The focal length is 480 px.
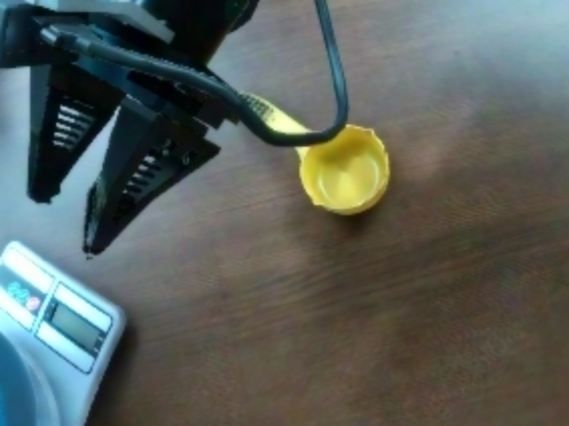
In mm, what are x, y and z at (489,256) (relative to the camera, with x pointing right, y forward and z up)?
(154, 337, -32)

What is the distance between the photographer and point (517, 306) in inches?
12.79

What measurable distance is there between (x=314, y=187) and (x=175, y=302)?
0.145m

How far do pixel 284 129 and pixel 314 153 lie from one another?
3.0 centimetres

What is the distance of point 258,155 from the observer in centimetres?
39.0

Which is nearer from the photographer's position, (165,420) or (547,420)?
(547,420)

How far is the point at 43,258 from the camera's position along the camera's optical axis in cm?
40.6

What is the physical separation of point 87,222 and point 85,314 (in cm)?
19.1

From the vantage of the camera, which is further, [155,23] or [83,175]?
[83,175]

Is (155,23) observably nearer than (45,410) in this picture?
Yes

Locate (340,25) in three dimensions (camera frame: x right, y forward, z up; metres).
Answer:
(0.046, 0.399, 0.166)

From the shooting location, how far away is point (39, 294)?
1.281ft

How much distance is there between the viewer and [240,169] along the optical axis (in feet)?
1.283

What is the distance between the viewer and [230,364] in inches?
14.27

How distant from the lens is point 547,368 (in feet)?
1.018

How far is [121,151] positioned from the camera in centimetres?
19.8

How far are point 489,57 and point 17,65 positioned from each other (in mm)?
354
